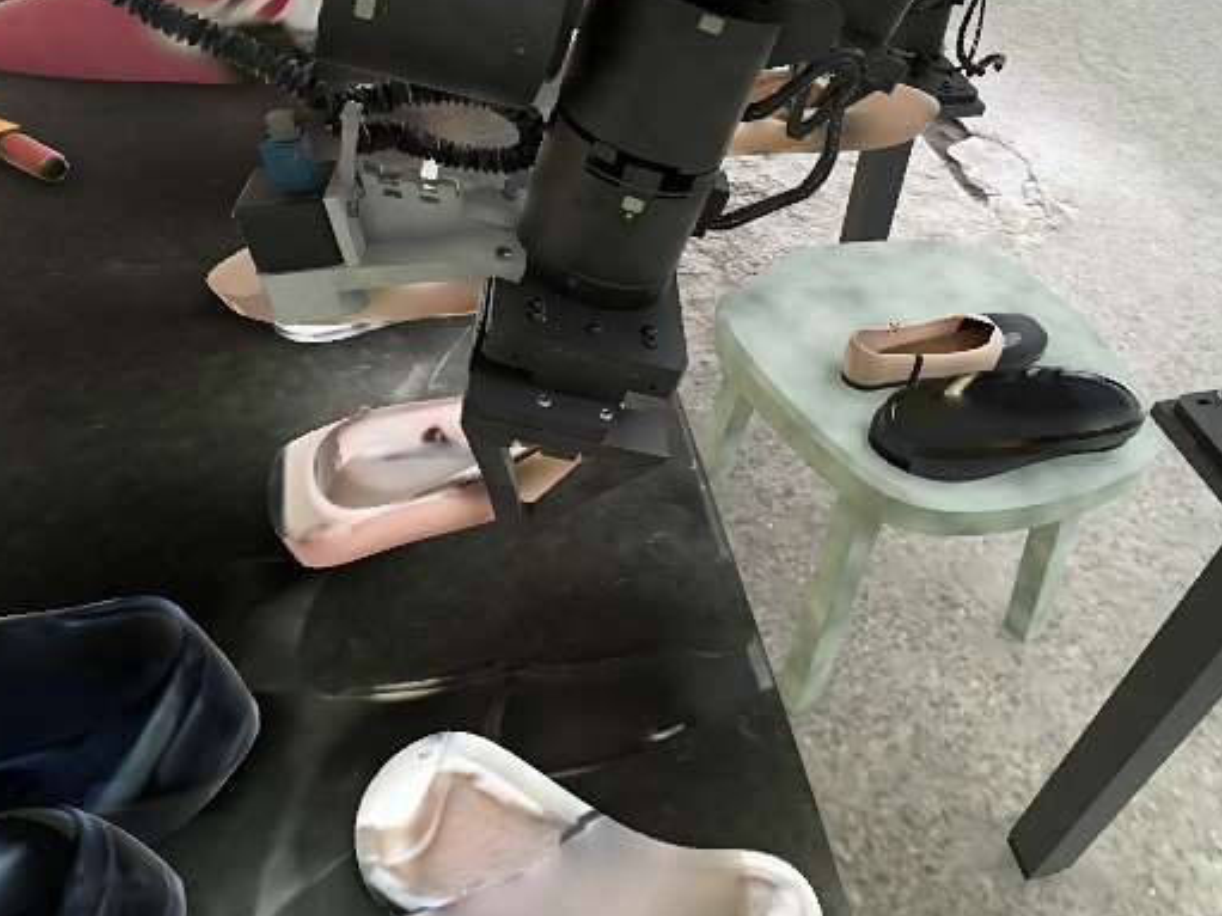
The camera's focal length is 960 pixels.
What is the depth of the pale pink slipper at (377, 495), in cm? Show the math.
Real size ≈ 7.8 cm
Endpoints: (354, 416), (392, 547)
Apparent size = √((392 - 354)² + (547 - 416)²) = 136 px
Depth = focal length × real size / apparent size = 960 × 7.8 / 136 = 55.1 cm
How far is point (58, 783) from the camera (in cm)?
36.1
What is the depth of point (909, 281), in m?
1.005
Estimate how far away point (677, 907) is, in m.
0.398
